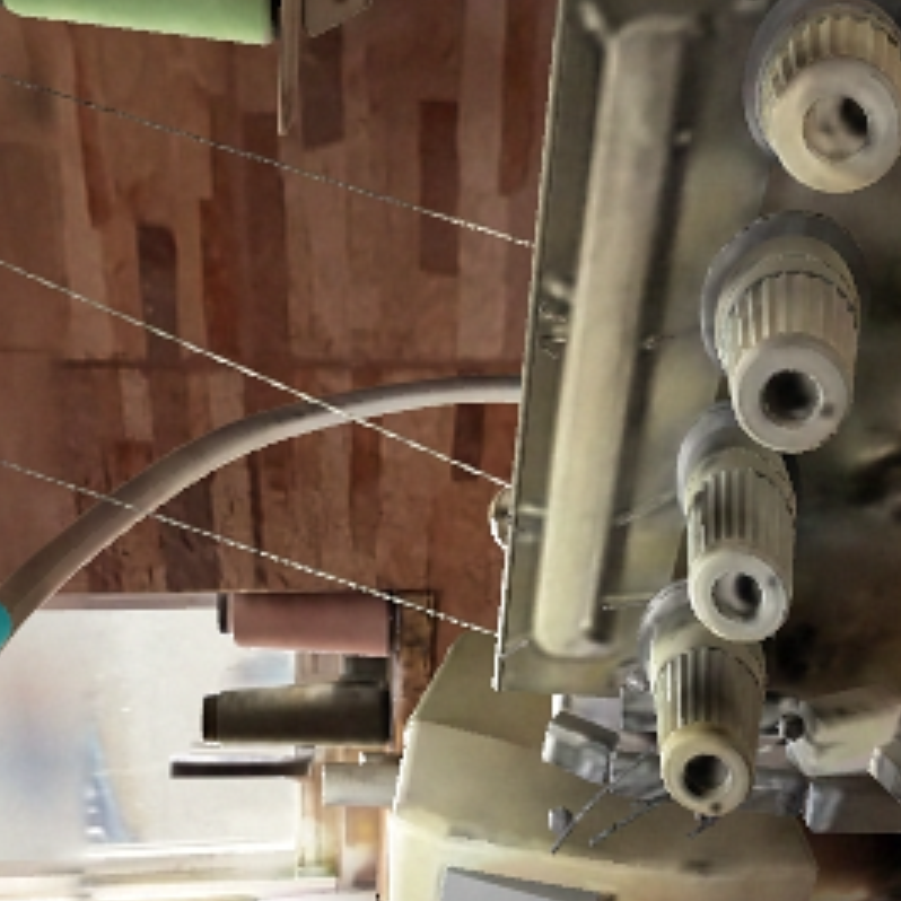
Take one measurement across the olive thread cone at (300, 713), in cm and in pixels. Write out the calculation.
Physical size ≈ 12.0 cm
Endpoints: (204, 713), (388, 713)
Apparent size = 388 - 204 = 184 px
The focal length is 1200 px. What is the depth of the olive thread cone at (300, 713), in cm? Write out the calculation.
Distance from the camera = focal length * physical size / apparent size = 1200 * 12.0 / 184 = 78.3 cm
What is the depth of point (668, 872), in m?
0.231
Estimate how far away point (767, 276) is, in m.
0.173
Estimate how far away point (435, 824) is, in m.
0.237
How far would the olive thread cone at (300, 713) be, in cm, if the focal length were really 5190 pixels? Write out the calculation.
Distance from the camera = focal length * physical size / apparent size = 5190 * 12.0 / 184 = 338.5 cm
